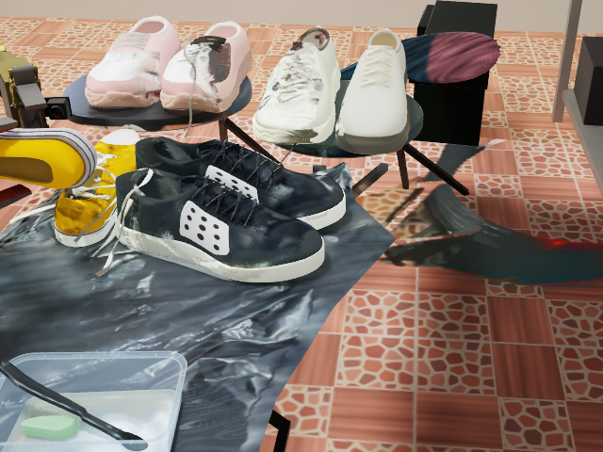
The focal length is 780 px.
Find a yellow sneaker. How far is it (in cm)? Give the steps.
Location: (20, 150)
Edge pixels: (47, 128), (47, 187)
Size in the image = 187 − 128 = 59 px
Real size ≈ 6.9 cm
Distance = focal length × real size / size in the image = 780 × 6.9 / 59 = 91.2 cm
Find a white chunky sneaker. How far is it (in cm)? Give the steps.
Location: (302, 118)
Edge pixels: (267, 82), (335, 109)
Size in the image = √((335 − 267)² + (109 − 82)²) = 73 px
Real size ≈ 12.4 cm
Distance = focal length × real size / size in the image = 780 × 12.4 / 73 = 132.5 cm
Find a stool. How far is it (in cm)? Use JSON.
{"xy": [413, 132], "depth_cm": 135.0}
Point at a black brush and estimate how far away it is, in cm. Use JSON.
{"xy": [57, 399], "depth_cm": 81.6}
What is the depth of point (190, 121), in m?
1.33
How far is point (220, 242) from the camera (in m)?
1.05
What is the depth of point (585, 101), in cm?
215.5
